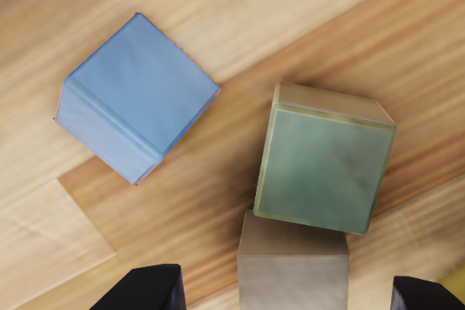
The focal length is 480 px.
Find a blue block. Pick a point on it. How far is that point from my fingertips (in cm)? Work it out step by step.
Where the fingertips would meet: pixel (287, 304), depth ≈ 12.2 cm
Blue block: pixel (161, 86), depth ≈ 12.6 cm
Forward = object depth - fingertip depth = 12.6 - 12.2 = 0.4 cm
Right of the fingertips ≈ -3.3 cm
Down from the fingertips ≈ -5.6 cm
Distance = √(forward² + right² + down²) = √(0.4² + (-3.3)² + (-5.6)²) = 6.5 cm
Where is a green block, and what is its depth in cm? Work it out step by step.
Pixel: (321, 146)
Edges: (264, 148), (385, 170)
Span in pixels = √((385 - 264)² + (170 - 148)²) = 123 px
True span ≈ 2.9 cm
Depth = focal length × true span / span in pixels = 480 × 2.9 / 123 = 11.3 cm
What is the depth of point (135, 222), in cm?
15.3
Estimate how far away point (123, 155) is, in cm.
13.1
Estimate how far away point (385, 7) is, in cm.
12.7
